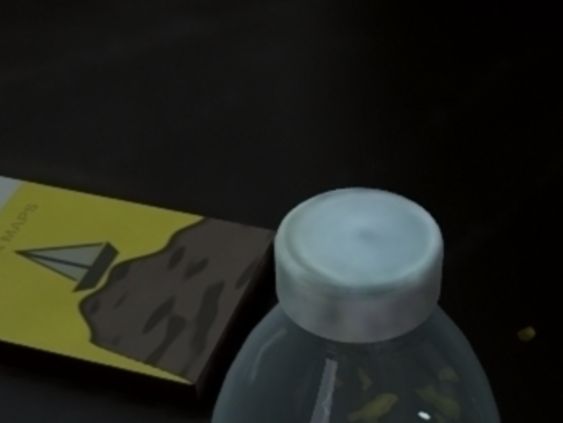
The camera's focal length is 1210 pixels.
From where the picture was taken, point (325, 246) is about 209 mm away.
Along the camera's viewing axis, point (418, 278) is 203 mm out.
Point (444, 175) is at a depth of 557 mm.
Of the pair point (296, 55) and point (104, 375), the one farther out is point (296, 55).
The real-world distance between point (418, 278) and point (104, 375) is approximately 270 mm.
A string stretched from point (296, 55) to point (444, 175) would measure 127 mm.
